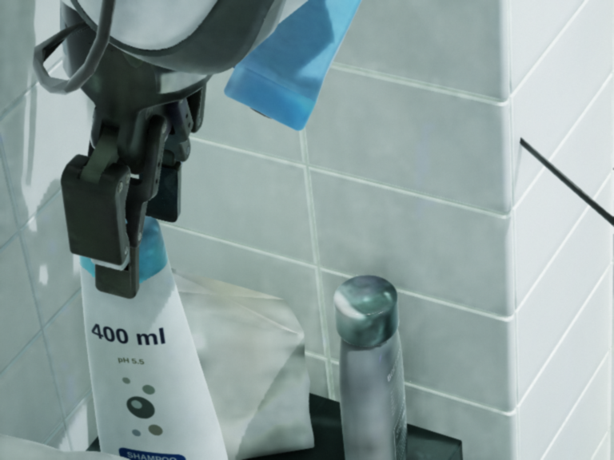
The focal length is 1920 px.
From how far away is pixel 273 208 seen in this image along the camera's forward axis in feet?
3.681

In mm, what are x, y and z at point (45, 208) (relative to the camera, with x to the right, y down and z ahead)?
(-147, -12, 1079)

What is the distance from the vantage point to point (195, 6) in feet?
2.282

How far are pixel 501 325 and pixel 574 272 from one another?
0.315 ft

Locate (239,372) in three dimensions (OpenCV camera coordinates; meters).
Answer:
(-0.040, 0.084, 1.128)

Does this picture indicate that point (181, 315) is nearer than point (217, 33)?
No

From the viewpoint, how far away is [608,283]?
1.232 metres

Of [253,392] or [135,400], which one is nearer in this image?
[135,400]

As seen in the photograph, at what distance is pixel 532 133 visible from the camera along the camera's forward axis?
1.035 m

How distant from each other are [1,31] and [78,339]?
22.3 centimetres

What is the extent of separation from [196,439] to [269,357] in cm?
8.2

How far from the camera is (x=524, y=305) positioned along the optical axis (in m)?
1.097

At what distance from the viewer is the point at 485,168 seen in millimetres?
1022

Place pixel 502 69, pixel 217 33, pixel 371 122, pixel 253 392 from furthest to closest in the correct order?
pixel 253 392, pixel 371 122, pixel 502 69, pixel 217 33

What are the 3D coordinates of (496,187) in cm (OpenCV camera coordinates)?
(10.1, -2.3, 102.6)

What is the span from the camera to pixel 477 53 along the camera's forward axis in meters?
0.978

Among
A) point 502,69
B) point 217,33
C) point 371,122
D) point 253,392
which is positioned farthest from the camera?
point 253,392

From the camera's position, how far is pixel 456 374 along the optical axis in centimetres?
113.0

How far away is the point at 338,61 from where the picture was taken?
102.7 cm

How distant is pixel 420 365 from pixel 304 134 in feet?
0.541

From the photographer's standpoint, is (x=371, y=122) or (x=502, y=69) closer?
(x=502, y=69)

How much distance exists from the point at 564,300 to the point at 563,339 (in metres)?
0.030

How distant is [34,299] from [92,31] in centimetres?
26.6
